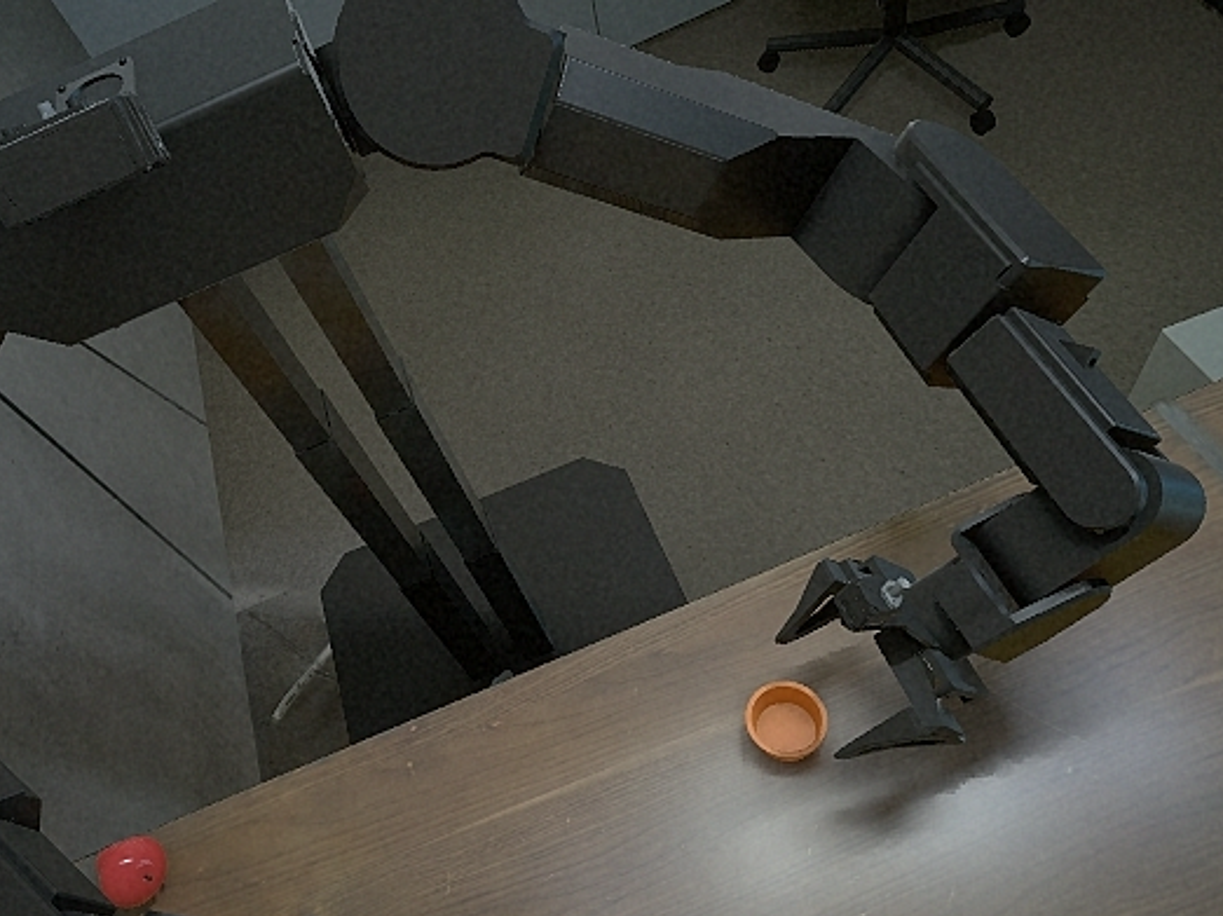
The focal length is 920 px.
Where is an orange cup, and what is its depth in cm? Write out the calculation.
Position in the image: (802, 725)
Opposite edges: (745, 721), (826, 721)
Size in the image = 826 - 745 = 81 px
Actual size: about 6.0 cm
Distance from the camera = focal length * actual size / size in the image = 920 * 6.0 / 81 = 68.1 cm
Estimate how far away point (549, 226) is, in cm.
239.8
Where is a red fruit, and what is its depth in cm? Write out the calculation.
Position in the image: (130, 863)
Opposite edges: (131, 838), (131, 906)
Size in the image = 906 - 838 = 68 px
Actual size: about 5.6 cm
Distance from the camera = focal length * actual size / size in the image = 920 * 5.6 / 68 = 75.8 cm
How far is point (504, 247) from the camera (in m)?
2.403
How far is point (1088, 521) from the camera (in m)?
0.515
